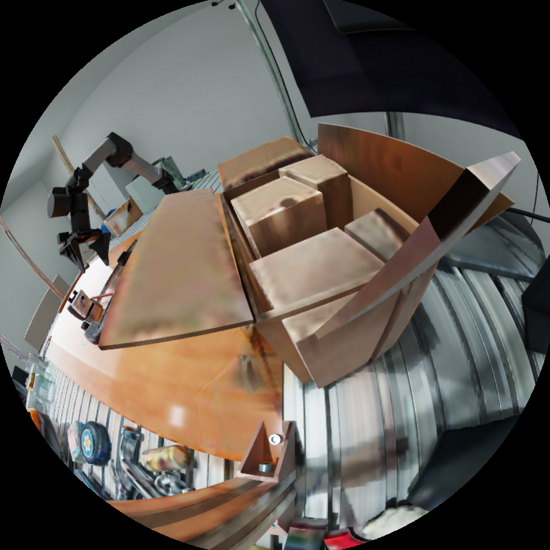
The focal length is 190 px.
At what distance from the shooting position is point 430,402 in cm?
9.7

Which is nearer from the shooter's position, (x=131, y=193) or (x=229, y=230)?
(x=229, y=230)

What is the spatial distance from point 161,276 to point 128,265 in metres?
0.019

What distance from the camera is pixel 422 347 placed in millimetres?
139

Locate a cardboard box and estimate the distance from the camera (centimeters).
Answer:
[203, 293], 6.6 centimeters

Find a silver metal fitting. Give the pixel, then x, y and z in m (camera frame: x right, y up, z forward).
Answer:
(128, 440), at (-0.170, -0.191, 0.120)

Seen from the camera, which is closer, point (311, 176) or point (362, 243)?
point (362, 243)

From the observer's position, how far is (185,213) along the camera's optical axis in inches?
4.60

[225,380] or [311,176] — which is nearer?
[311,176]

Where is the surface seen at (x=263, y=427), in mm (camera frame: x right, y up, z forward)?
(-10, -126, 127)

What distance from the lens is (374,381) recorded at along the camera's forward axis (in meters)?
0.129

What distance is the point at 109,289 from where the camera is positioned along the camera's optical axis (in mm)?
412

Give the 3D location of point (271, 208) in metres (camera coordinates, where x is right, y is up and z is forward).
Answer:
(-0.002, 0.038, 0.106)

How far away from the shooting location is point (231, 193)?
0.168 metres

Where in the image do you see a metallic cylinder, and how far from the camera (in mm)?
[160,462], 96 mm

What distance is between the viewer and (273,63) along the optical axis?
0.365 meters

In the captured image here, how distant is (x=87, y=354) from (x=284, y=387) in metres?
0.452

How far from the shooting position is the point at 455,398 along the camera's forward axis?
0.285 ft

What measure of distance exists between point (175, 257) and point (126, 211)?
1.107 m

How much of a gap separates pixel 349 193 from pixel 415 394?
0.552 feet
